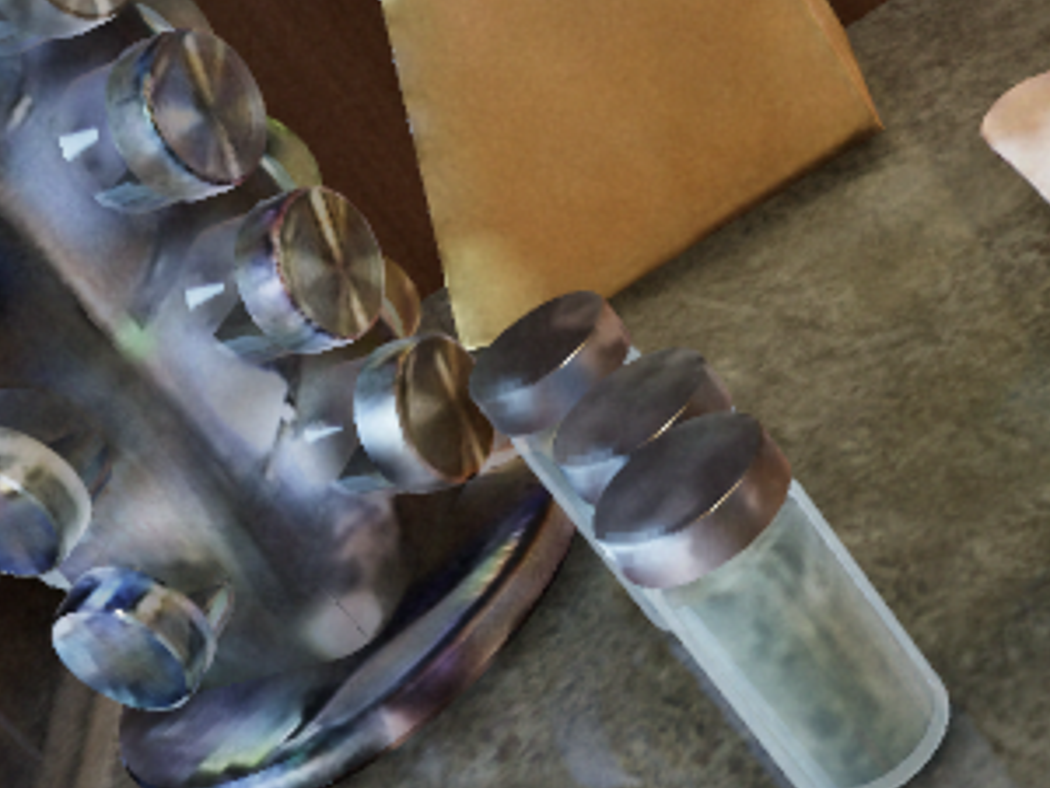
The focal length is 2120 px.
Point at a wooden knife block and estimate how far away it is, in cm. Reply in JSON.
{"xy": [565, 5], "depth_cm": 73.7}
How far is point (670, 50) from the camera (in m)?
0.75
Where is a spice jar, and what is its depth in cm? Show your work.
Pixel: (852, 674)
Opposite edges: (738, 713), (885, 605)
Apparent span = sqrt((885 - 738)^2 + (713 - 605)^2) = 182 px
Actual span ≈ 4.1 cm
Distance = focal length * actual span / apparent span = 2120 * 4.1 / 182 = 47.8 cm
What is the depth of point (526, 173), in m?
0.76
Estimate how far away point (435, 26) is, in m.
0.74
